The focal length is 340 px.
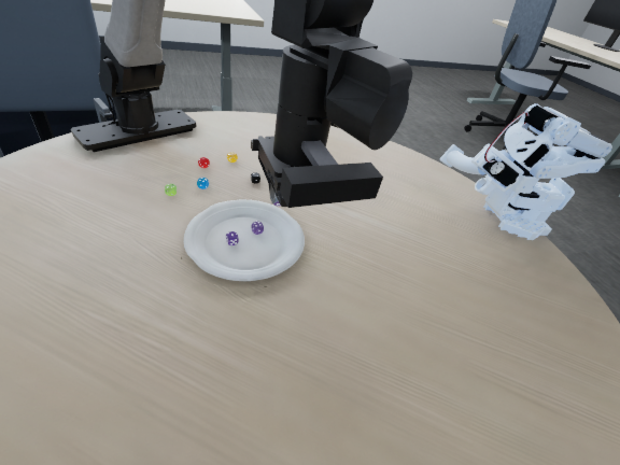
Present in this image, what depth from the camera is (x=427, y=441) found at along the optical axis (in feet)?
1.02

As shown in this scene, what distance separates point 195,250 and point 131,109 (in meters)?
0.32

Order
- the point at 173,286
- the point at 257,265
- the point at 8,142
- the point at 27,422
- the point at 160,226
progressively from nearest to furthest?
the point at 27,422 < the point at 173,286 < the point at 257,265 < the point at 160,226 < the point at 8,142

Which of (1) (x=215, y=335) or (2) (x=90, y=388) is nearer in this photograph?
(2) (x=90, y=388)

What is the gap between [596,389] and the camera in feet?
1.24

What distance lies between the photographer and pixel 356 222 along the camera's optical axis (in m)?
0.54

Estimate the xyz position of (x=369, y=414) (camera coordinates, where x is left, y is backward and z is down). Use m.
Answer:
(-0.057, -0.321, 0.172)

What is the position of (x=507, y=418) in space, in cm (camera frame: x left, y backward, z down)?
(-19.8, -33.8, 18.6)

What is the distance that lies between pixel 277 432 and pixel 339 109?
0.932 feet

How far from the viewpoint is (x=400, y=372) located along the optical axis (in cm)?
35.8

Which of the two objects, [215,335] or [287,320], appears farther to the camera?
[287,320]

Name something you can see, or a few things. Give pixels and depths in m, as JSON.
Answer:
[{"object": "white plate", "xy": [208, 254], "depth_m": 0.437}]

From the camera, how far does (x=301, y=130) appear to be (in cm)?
33.3

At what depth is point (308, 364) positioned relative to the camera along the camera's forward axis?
0.35m

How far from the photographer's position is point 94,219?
1.508ft

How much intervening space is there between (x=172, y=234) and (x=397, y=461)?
0.37 m

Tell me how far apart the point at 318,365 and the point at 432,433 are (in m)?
0.12

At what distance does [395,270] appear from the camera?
18.52 inches
